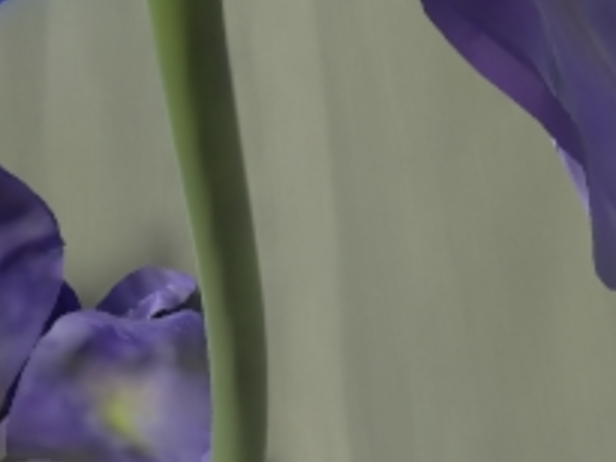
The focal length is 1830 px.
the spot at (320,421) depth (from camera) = 422 mm
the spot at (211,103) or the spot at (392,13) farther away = the spot at (392,13)
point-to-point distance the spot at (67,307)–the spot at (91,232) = 46 mm
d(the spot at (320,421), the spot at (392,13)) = 102 mm
